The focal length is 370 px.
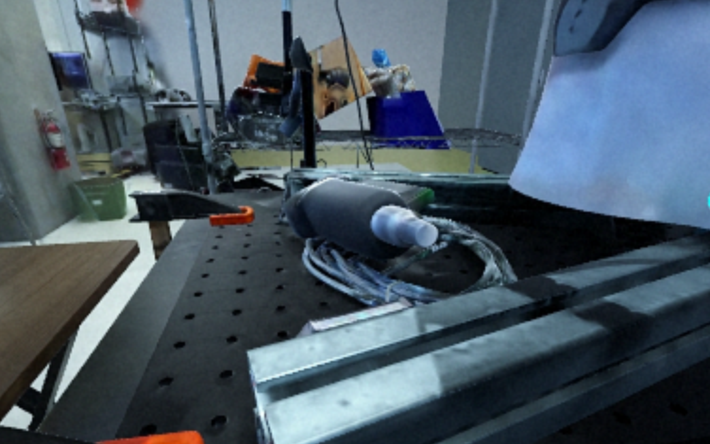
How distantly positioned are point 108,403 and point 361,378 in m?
0.131

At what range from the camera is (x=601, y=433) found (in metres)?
0.131

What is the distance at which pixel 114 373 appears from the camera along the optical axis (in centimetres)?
17.2

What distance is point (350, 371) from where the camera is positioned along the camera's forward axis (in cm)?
11.5

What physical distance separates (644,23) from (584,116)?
47mm

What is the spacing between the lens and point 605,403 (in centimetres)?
13.9

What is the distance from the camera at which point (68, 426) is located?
14.2 centimetres

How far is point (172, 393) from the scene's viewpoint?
0.143m

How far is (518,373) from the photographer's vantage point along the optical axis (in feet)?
0.349

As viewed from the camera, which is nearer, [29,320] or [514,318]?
[514,318]

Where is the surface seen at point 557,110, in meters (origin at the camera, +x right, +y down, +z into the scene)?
(0.125, -0.067, 0.237)

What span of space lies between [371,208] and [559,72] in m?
0.148

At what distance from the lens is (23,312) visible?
32.9 centimetres

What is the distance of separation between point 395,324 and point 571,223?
27.8cm

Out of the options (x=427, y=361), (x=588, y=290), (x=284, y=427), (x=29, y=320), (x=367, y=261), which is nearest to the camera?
(x=284, y=427)

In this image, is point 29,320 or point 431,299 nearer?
point 431,299

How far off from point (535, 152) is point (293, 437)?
0.237 metres

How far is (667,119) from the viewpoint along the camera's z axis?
195 millimetres

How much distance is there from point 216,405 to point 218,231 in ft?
0.679

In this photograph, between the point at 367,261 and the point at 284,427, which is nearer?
the point at 284,427

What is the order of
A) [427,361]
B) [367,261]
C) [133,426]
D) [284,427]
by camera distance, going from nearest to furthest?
[284,427] → [427,361] → [133,426] → [367,261]

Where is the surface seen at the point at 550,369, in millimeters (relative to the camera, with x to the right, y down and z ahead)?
(60, 46, 114)

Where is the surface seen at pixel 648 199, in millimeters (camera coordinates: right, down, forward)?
(154, -11, 201)
